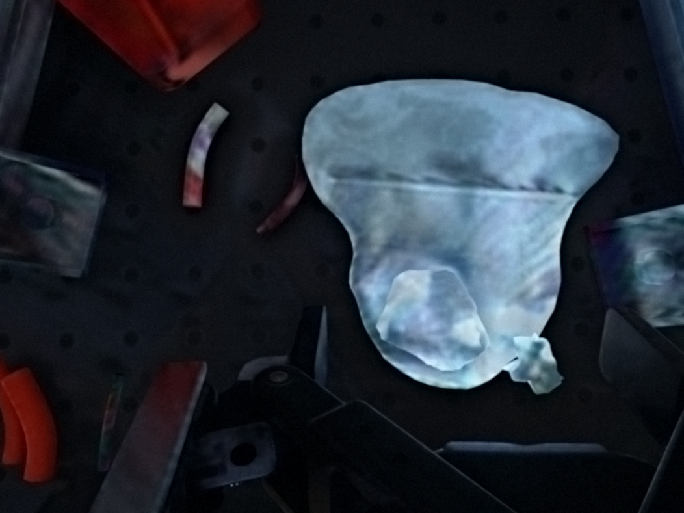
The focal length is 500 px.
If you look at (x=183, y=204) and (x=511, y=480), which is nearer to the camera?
(x=511, y=480)

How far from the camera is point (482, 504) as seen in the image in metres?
0.07

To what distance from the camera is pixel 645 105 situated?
0.20 meters

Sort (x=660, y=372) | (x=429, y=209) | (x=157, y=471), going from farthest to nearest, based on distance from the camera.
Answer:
(x=429, y=209), (x=660, y=372), (x=157, y=471)

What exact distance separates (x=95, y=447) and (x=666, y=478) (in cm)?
19.6

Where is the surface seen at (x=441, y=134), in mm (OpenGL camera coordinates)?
(36, 44, -178)

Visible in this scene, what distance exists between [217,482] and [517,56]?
0.19 metres

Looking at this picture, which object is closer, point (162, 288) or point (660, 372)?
point (660, 372)

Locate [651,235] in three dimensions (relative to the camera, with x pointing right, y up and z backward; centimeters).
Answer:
(11.9, 0.8, -18.7)

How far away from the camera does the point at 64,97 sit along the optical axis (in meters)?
0.21

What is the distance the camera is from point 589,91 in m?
0.20

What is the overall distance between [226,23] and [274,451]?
0.16m

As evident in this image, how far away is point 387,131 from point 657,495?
138 millimetres

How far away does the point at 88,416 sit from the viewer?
203 millimetres

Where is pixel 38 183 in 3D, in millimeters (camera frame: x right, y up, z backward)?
(-118, 29, -201)

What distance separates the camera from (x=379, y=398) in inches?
7.75

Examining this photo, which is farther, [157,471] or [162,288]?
[162,288]

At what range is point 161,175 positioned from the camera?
0.674 ft

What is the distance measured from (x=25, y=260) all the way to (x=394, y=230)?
0.14 meters

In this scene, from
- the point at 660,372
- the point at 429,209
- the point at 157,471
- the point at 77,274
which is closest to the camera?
the point at 157,471

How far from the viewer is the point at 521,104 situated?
0.595ft

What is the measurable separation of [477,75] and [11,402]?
0.715ft

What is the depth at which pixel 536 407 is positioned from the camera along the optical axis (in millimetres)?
193
